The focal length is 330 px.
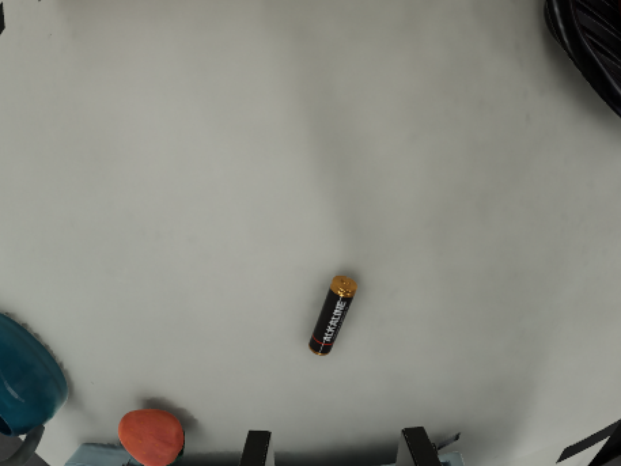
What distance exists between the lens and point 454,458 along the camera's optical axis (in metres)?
0.201

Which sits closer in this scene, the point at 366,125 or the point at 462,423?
the point at 366,125

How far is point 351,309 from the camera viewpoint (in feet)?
0.615

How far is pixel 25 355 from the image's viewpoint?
0.190m

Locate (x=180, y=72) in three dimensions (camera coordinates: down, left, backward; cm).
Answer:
(-7.7, 6.1, -13.7)

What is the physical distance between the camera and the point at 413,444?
3.04 inches

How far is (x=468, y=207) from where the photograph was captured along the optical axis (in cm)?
16.1

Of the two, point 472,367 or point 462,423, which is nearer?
point 472,367

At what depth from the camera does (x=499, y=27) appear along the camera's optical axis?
123mm

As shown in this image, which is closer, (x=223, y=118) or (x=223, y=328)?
(x=223, y=118)

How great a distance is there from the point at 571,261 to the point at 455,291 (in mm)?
89

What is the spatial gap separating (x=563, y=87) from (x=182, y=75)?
0.195 metres

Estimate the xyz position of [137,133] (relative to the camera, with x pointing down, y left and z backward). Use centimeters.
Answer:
(-5.2, 8.7, -14.9)

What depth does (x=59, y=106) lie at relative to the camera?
0.460ft

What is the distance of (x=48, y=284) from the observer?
18.7cm

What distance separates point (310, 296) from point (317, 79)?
0.114m

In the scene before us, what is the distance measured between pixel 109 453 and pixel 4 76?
0.354 metres

